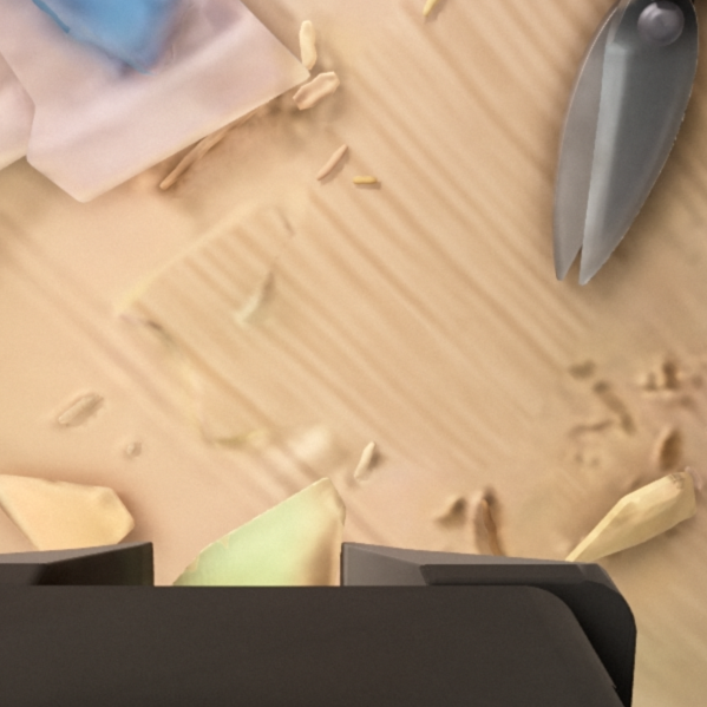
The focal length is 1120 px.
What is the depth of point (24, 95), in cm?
22.1
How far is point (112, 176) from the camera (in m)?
0.228
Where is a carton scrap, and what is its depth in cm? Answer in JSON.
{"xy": [642, 519], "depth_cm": 25.4}
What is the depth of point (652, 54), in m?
0.216
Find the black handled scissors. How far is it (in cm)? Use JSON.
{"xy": [608, 156], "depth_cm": 22.5}
